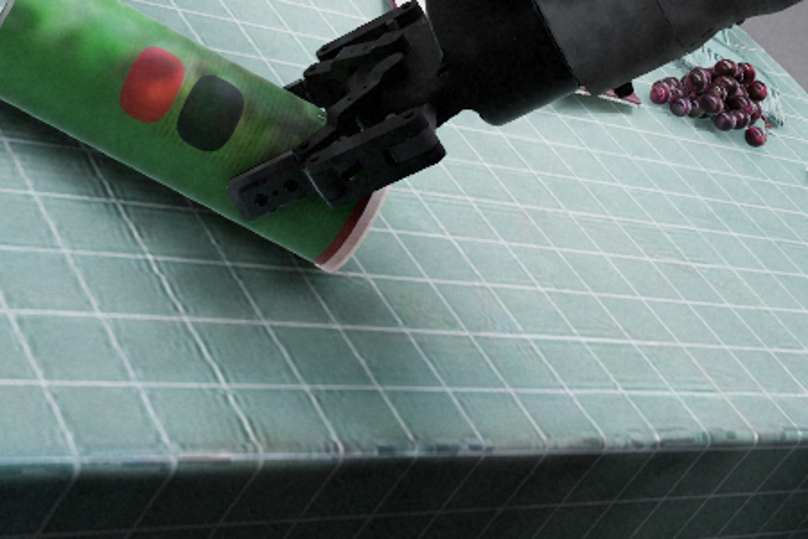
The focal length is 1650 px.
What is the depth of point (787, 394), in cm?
100.3
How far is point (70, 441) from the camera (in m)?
0.630
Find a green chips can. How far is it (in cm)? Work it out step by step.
Pixel: (69, 51)
Endpoints: (148, 175), (214, 52)
Span in the image = √((214 − 148)² + (175 − 52)²) = 140 px
True span ≈ 6.7 cm
Distance from the camera = focal length × true span / span in the image = 1650 × 6.7 / 140 = 79.0 cm
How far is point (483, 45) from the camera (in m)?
0.738
